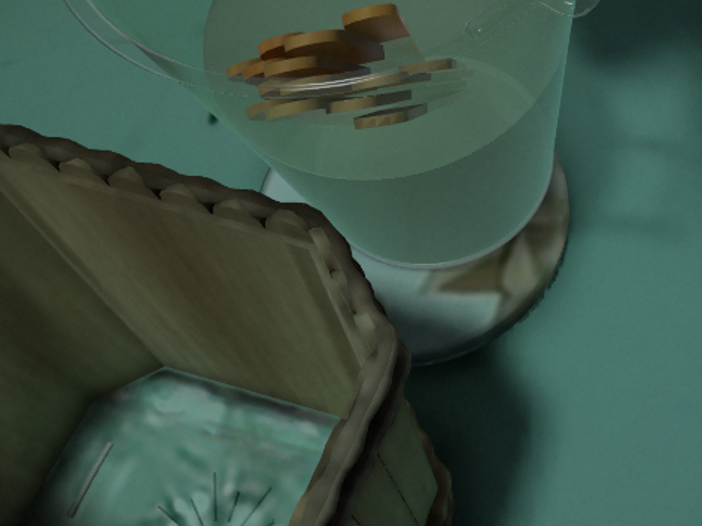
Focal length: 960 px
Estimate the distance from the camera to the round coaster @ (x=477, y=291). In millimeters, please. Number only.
243
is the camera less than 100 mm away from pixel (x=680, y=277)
no
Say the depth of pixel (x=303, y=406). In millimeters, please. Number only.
243
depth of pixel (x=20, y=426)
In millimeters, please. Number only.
235
